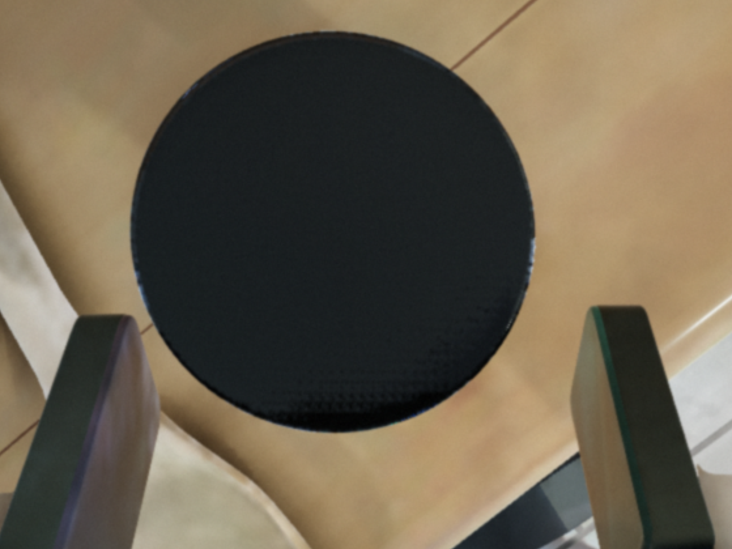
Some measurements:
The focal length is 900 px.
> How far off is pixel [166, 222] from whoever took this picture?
3.8 inches
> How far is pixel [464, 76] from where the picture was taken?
7.1 inches
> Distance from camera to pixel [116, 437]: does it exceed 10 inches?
no
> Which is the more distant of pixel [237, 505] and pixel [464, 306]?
pixel [237, 505]
